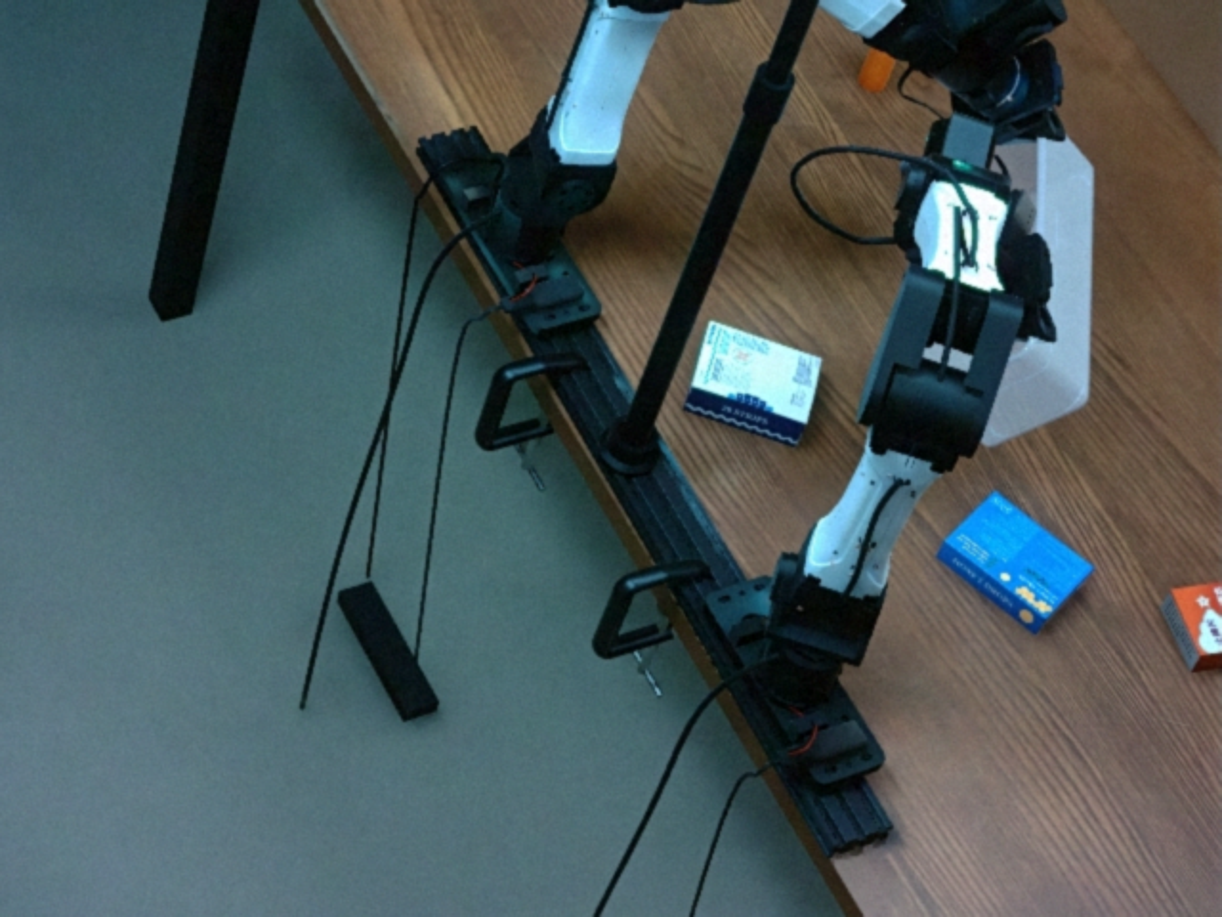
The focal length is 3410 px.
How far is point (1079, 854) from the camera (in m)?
2.84
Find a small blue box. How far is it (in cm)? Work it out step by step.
Location: (1053, 570)
Edges: (963, 521), (1065, 601)
Size in the image = sqrt((1065 - 963)^2 + (601 - 521)^2) = 130 px
Actual size ≈ 11.3 cm
Depth = focal length * actual size / size in the image = 3410 * 11.3 / 130 = 296.4 cm
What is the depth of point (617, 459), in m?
2.94
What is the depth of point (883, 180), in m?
3.27
